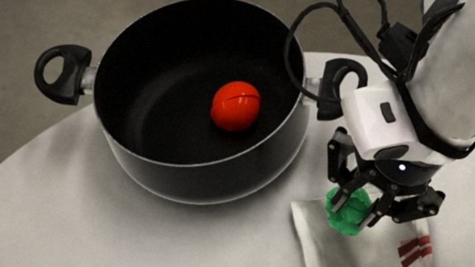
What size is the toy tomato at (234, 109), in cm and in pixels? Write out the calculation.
Actual size ≈ 5.9 cm
Edge pixels: (230, 130), (241, 81)
Size in pixels = √((241 − 230)² + (130 − 81)²) = 50 px
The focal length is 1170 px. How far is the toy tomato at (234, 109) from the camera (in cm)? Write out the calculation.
Depth = focal length × actual size / size in pixels = 1170 × 5.9 / 50 = 138.1 cm
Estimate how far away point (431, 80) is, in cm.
101.0
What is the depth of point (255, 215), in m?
1.343
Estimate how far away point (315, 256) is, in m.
1.294
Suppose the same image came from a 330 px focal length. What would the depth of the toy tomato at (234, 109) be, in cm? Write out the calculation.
Depth = focal length × actual size / size in pixels = 330 × 5.9 / 50 = 38.9 cm
